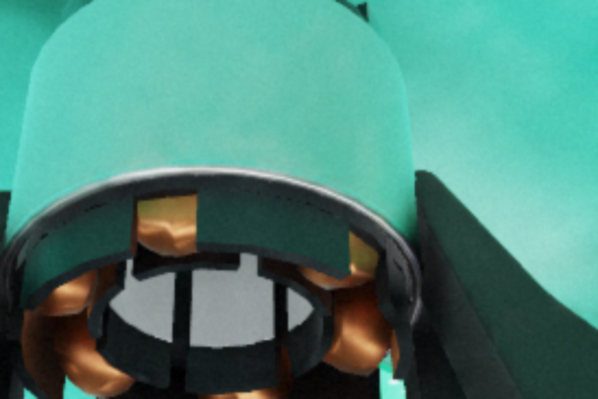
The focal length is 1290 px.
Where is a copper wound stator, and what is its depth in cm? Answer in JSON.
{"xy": [132, 214], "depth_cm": 11.8}
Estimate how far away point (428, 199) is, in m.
0.133
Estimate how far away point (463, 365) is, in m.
0.114
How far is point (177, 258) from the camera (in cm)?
12.3
